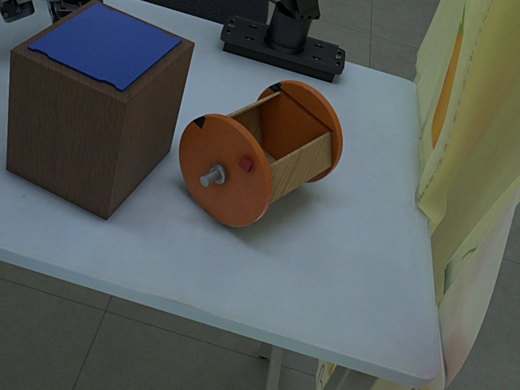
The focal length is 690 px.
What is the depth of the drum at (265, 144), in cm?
79.4
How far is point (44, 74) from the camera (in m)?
0.676
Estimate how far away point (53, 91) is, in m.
0.684
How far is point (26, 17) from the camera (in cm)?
103.9
